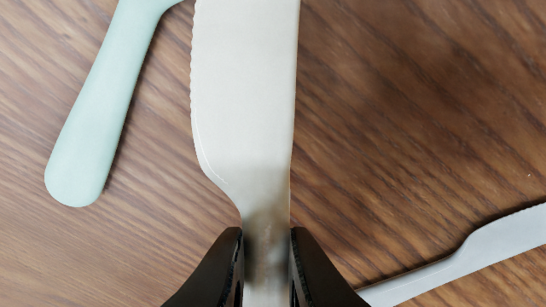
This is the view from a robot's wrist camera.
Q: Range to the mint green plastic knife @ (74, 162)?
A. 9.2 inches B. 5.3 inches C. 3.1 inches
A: B. 5.3 inches
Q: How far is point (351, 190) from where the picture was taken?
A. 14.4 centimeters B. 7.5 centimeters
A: A. 14.4 centimeters
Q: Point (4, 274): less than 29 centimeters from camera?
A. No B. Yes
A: B. Yes
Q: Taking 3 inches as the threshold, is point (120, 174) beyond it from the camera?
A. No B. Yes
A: B. Yes
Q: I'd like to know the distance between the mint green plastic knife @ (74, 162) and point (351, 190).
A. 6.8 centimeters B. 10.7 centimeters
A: B. 10.7 centimeters
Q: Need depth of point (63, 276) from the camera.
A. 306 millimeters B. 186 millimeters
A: B. 186 millimeters
